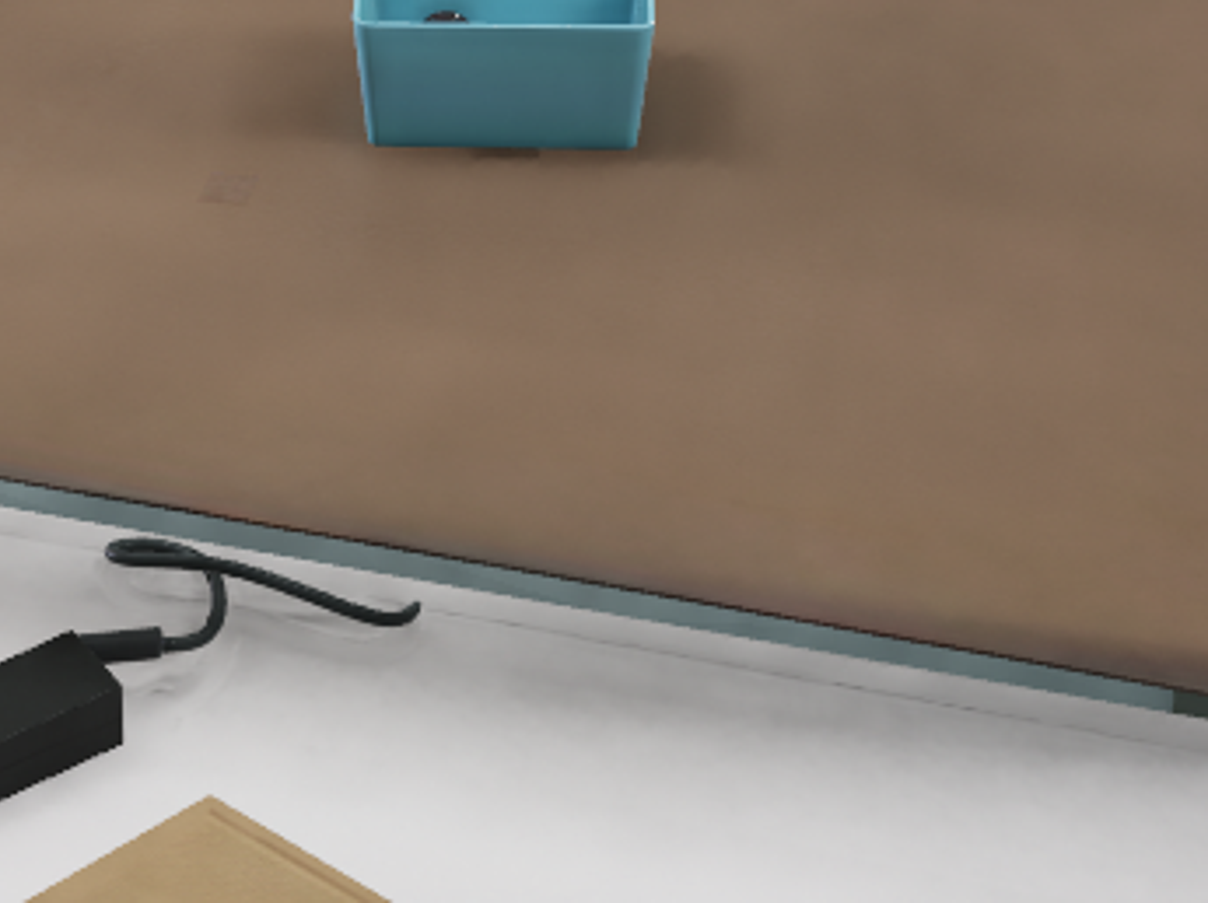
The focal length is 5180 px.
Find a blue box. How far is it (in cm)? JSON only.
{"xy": [572, 5], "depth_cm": 257.0}
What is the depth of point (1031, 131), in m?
2.502
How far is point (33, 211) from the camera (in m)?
2.469
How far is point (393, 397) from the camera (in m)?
2.308
